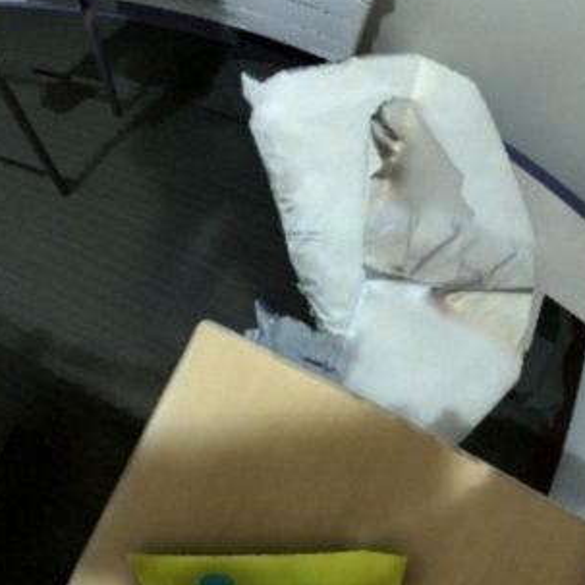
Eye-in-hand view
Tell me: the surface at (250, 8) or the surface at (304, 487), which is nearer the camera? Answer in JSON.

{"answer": "surface at (304, 487)"}

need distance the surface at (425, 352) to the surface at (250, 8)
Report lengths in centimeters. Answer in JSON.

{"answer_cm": 96.9}

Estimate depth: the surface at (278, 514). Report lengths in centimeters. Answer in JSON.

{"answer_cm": 13.8}

